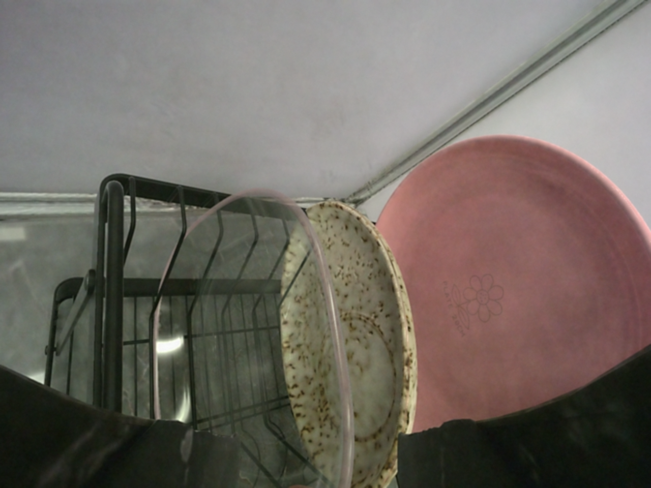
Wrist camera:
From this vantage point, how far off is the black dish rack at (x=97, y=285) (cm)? 13.8 centimeters
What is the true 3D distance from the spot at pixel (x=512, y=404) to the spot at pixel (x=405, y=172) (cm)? 56.1 centimeters
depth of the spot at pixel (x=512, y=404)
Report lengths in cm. 17.6 centimeters
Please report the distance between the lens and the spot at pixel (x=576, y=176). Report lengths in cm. 14.5 centimeters
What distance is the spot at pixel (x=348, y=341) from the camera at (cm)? 19.7 centimeters
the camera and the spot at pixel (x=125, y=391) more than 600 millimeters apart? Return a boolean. false
